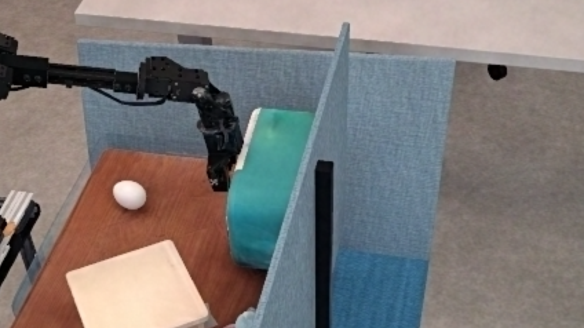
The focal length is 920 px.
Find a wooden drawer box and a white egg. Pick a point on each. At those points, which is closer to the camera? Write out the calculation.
Wooden drawer box: at (117, 303), depth ~ 117.1 cm
White egg: at (132, 199), depth ~ 140.5 cm
Depths: 117.1 < 140.5
Closer: wooden drawer box
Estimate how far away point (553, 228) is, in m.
2.269
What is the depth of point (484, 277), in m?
2.170
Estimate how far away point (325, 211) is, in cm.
117.0
